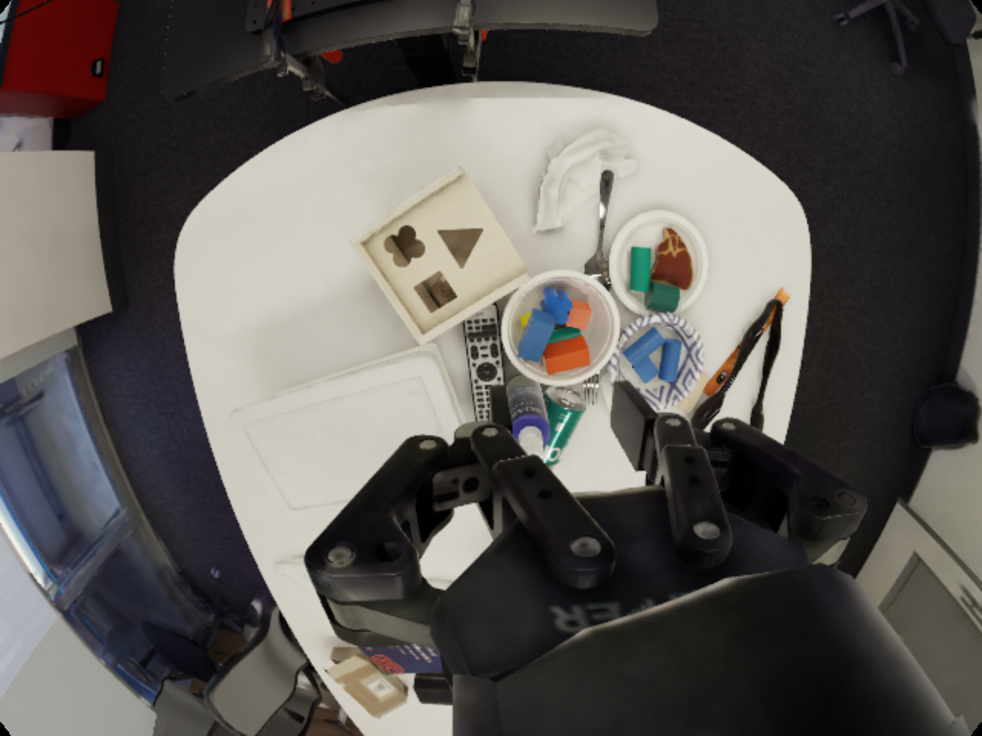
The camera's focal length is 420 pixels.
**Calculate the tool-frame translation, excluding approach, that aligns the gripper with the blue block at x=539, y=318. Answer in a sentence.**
Aligning the claw with the blue block at x=539, y=318 in the gripper's frame takes 41mm to the right and 47mm down.

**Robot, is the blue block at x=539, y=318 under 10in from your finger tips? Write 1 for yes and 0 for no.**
0

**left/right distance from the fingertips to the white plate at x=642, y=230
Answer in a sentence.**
Compared with the fingertips, the white plate at x=642, y=230 sits off to the side by 191mm to the right.

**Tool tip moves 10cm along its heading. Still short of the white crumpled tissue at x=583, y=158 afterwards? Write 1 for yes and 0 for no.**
1

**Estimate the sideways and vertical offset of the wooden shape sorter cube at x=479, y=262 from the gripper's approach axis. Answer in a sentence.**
The alignment correction needed for the wooden shape sorter cube at x=479, y=262 in the gripper's own frame is 32mm to the left and 27mm up.

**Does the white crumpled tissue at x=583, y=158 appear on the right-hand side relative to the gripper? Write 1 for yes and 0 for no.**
1

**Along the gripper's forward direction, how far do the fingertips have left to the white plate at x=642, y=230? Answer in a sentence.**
In the gripper's forward direction, the gap from the tips to the white plate at x=642, y=230 measures 400mm.

